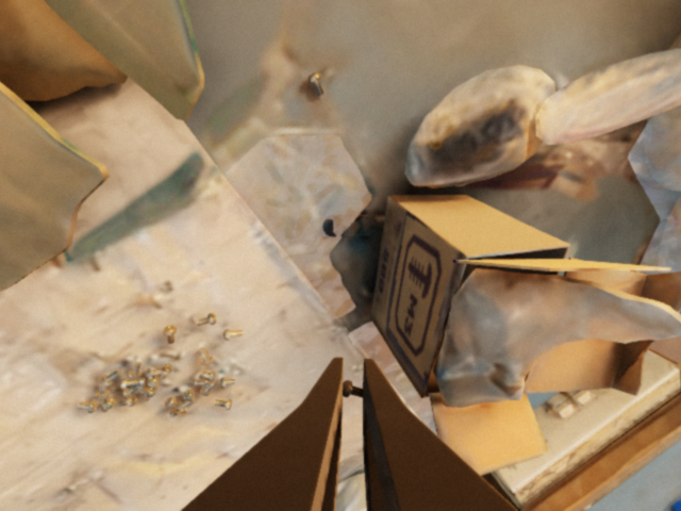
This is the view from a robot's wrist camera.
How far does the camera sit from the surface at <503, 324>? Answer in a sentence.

The camera is 111 mm from the surface at <503, 324>.

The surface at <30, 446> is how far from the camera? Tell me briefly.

155 mm or so.

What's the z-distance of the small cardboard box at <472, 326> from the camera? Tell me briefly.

Around 117 mm.

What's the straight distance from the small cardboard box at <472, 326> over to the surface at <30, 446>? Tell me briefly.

approx 195 mm

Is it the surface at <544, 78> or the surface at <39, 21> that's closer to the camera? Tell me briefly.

the surface at <39, 21>

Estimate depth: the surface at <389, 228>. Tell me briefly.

162 mm from the camera.

